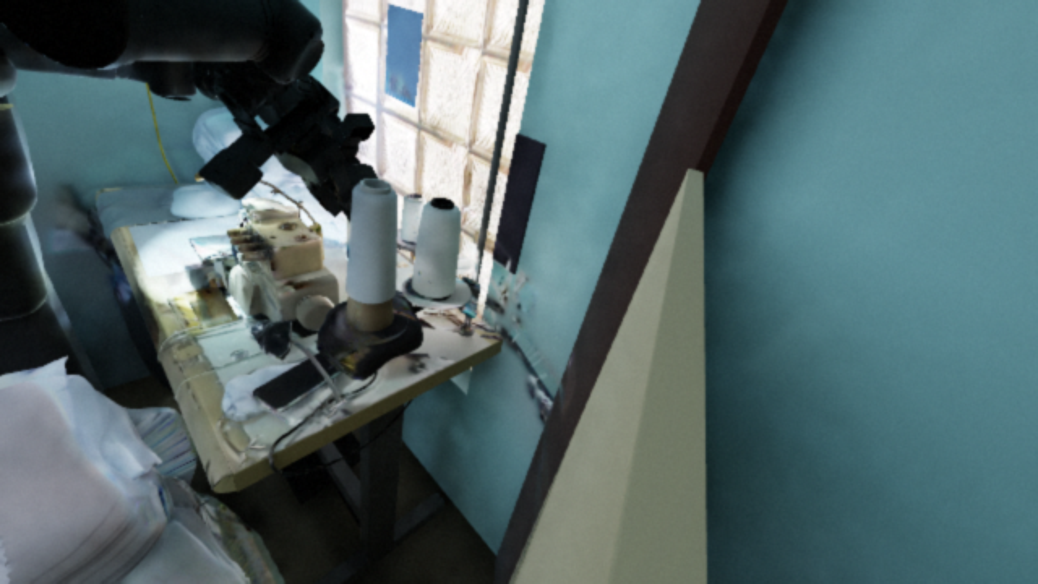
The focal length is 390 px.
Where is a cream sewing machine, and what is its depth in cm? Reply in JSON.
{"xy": [305, 266], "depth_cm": 73.6}
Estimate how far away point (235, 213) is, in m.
1.08
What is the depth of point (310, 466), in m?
1.23
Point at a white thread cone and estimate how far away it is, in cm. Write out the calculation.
Position in the image: (440, 253)
Edges: (431, 301), (443, 198)
Span in pixels = √((443 - 431)² + (301 - 198)²) = 104 px
True span ≈ 17.7 cm
Depth = focal length × true span / span in pixels = 390 × 17.7 / 104 = 66.4 cm
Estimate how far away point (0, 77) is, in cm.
19.7
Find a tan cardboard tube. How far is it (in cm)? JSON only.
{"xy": [356, 318], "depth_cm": 56.8}
